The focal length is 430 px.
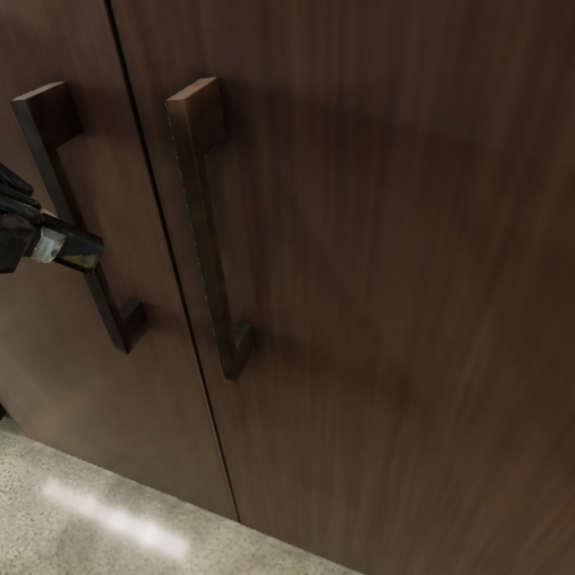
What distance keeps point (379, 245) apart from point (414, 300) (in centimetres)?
4.8

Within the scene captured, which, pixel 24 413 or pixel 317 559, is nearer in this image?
pixel 317 559

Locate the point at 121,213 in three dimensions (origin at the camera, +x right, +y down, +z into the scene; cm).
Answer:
(-14.1, -6.0, 34.4)

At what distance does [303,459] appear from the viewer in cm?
47.6

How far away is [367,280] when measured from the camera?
31.4cm

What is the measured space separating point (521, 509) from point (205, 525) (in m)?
0.49

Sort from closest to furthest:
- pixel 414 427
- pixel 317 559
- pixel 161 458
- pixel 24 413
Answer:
1. pixel 414 427
2. pixel 161 458
3. pixel 317 559
4. pixel 24 413

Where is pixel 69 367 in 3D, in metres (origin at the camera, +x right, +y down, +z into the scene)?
(-0.301, 0.111, 0.534)

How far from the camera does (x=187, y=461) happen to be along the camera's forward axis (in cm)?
58.2

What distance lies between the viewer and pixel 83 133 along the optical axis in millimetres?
310

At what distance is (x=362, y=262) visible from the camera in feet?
1.01

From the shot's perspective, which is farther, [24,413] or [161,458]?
[24,413]

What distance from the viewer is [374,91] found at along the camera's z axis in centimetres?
24.6

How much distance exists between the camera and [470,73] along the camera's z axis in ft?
0.76

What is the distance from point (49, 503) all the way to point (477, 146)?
2.829 feet

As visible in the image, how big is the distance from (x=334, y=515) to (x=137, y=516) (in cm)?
38.8

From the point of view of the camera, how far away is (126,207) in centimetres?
33.9

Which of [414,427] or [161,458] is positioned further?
[161,458]

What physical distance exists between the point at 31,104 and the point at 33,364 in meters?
0.44

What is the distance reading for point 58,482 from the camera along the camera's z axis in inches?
29.28

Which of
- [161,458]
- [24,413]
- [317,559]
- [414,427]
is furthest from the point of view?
[24,413]

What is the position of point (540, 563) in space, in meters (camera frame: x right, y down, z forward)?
(0.239, 0.272, 0.444)

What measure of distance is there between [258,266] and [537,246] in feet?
0.56
